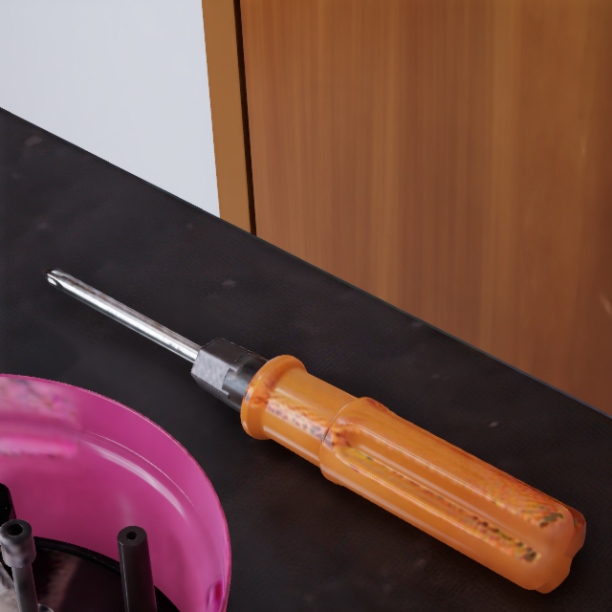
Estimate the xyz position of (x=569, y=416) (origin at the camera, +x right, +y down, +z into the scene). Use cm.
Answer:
(6.4, 2.7, 47.9)

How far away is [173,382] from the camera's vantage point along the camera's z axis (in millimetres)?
494

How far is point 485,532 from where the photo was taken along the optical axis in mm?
428

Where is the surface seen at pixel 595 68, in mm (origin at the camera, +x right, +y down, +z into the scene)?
(132, -108, 892)

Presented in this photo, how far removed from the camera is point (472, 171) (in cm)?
101.5

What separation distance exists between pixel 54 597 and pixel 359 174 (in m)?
0.73

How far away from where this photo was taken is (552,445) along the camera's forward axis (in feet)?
1.55

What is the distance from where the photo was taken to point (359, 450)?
449 mm

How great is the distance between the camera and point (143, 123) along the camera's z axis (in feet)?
4.45

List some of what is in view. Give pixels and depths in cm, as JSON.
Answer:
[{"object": "orange screwdriver", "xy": [365, 443], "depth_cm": 44.8}]

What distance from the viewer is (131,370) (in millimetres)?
499

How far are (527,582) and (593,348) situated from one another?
0.57 metres

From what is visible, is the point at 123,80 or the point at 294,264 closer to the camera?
the point at 294,264

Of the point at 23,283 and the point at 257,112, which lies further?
the point at 257,112

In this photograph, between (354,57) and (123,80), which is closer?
(354,57)

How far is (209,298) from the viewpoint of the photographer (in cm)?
52.1

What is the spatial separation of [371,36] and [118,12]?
322 millimetres

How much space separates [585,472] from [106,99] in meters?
0.97
